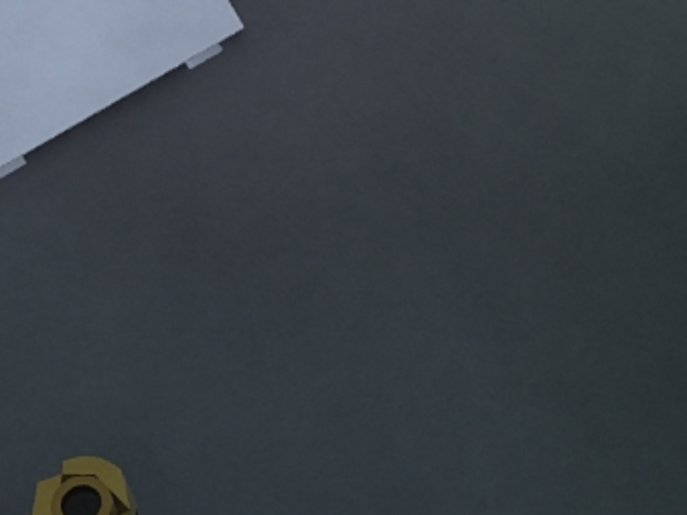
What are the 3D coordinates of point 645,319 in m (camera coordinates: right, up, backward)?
(0.043, -0.009, -0.235)

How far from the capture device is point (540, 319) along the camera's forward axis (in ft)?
0.76

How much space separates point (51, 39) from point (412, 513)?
0.08 metres

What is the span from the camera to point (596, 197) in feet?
0.79

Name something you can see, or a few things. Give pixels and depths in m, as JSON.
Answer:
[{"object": "white battery cover", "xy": [57, 53], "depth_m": 0.228}]

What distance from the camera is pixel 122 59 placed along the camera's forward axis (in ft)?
0.76

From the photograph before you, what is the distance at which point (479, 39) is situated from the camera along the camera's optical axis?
0.803 feet

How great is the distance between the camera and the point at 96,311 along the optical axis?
0.22m

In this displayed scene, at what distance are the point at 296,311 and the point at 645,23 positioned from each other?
2.86 inches

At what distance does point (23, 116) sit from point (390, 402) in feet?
0.21

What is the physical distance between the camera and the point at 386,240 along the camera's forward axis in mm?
232

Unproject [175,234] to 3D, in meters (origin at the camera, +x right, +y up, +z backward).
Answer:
(-0.024, 0.003, -0.227)

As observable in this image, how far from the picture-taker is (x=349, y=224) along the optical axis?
0.23 m

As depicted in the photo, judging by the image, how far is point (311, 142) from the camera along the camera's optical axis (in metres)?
0.23
